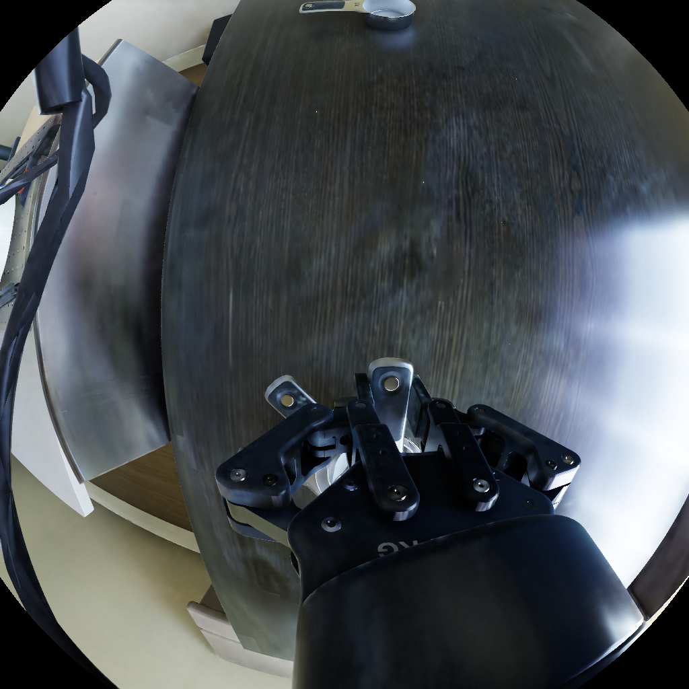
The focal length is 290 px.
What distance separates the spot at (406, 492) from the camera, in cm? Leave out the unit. 6.8
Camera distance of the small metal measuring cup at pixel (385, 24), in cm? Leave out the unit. 16.5
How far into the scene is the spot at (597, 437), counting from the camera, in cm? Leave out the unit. 21.8
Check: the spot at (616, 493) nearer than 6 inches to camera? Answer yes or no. no
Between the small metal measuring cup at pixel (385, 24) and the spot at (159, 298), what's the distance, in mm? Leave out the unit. 417
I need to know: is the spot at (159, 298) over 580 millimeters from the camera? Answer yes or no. no
